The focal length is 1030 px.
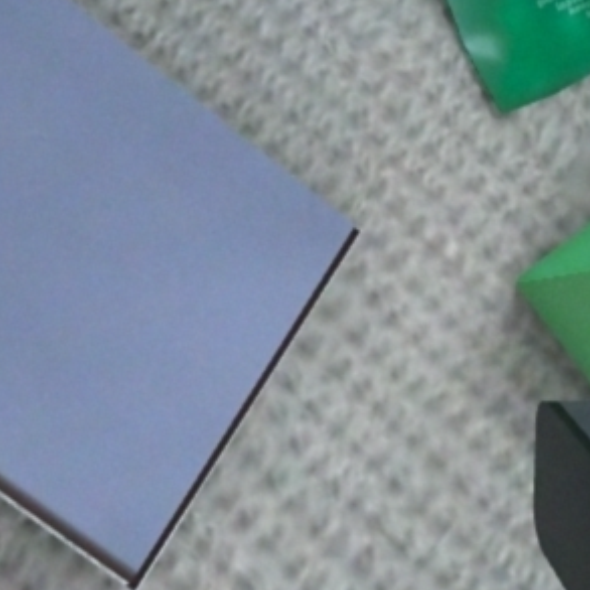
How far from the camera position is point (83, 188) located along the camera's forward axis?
21.3cm

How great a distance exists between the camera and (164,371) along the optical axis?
216mm

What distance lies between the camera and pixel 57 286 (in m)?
0.209

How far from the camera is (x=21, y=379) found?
0.674 ft

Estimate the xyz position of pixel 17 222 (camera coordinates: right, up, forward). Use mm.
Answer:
(-57, 15, 207)

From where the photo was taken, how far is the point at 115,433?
0.694ft

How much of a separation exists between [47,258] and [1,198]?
16 mm

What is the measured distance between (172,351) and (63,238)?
33mm

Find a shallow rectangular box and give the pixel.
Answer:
(49, 172)

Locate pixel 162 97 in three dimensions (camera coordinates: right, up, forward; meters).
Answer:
(-0.029, 0.043, 0.221)

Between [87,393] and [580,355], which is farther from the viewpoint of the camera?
[580,355]

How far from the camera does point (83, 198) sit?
0.213m

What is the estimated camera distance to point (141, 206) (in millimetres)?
217

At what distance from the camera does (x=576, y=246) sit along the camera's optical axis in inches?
11.45

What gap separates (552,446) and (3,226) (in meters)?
0.118
